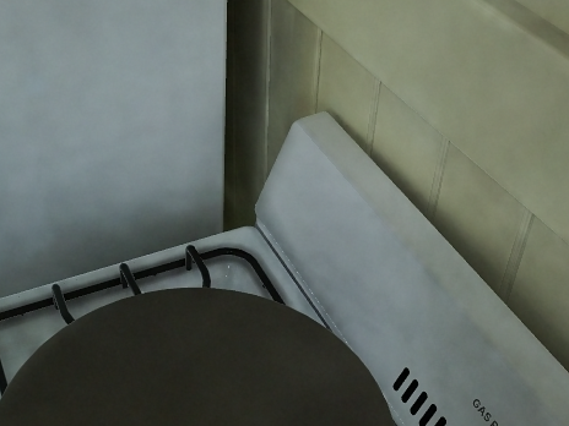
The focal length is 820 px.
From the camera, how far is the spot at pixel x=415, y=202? About 640 millimeters.
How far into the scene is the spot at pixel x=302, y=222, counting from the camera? Roughly 680 millimeters from the viewpoint.
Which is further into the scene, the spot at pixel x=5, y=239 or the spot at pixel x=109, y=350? Farther: the spot at pixel x=5, y=239
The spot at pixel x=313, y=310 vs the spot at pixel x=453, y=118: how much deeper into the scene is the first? The spot at pixel x=313, y=310 is 141 millimeters farther back.
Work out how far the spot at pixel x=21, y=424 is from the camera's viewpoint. It's roughly 87 millimeters from the lens.
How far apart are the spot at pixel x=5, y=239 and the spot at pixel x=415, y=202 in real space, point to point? About 342 millimeters apart.
